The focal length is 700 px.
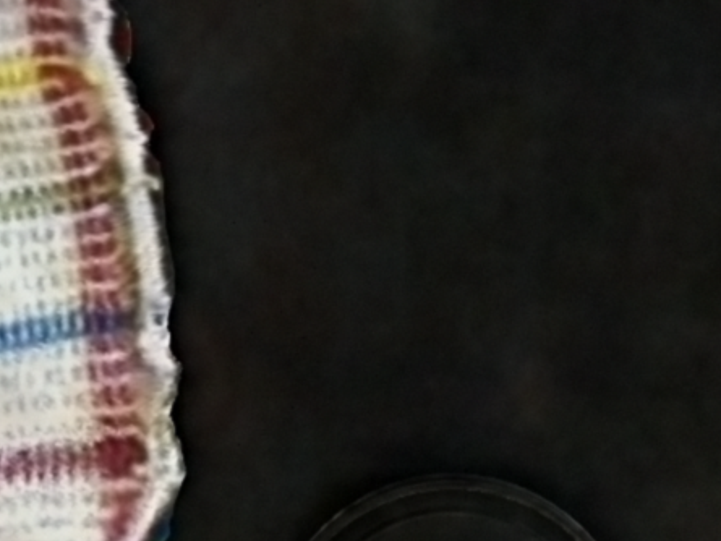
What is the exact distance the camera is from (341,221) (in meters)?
0.162

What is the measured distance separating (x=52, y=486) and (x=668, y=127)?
0.159 metres

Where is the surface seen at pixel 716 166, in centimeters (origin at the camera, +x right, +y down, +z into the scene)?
(8.2, -2.4, 15.3)

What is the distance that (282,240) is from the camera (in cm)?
16.3

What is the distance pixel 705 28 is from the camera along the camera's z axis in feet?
0.501

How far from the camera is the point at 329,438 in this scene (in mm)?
162

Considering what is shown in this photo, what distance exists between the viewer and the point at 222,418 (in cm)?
16.5

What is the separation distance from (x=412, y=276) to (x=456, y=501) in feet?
0.164

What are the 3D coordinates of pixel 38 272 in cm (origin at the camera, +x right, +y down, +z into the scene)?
(-7.1, 0.0, 16.6)

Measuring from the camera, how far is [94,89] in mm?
162

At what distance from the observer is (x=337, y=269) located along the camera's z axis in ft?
0.532

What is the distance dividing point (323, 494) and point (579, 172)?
0.303 feet

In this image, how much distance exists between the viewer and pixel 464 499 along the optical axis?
15.8 cm

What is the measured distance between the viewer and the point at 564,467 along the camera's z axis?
157mm

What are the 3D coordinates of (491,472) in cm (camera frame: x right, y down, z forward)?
(3.0, 4.4, 15.9)
